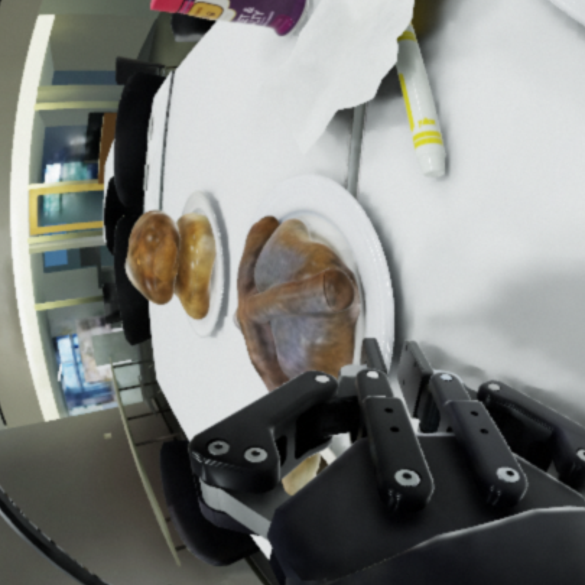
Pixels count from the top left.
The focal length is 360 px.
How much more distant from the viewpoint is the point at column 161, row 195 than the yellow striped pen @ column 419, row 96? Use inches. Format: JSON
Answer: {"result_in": 20.0}
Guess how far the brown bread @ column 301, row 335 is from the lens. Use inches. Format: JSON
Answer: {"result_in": 8.4}
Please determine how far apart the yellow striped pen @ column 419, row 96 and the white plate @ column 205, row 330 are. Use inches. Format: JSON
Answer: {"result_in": 14.3}
